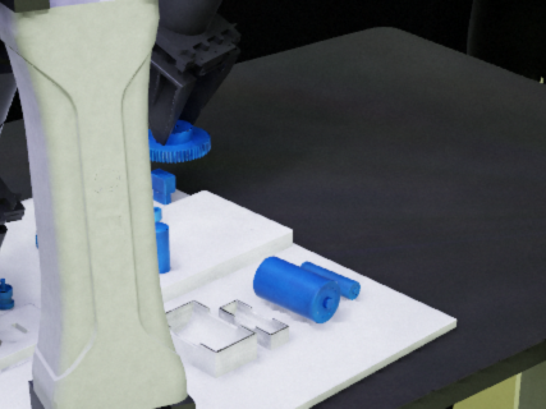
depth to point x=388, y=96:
1.50 meters
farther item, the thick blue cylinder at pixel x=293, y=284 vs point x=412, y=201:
point x=412, y=201
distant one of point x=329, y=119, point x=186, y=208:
point x=329, y=119
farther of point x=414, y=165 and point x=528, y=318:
point x=414, y=165
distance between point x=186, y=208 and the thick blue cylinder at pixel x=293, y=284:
0.18 meters
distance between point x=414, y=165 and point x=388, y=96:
0.17 meters
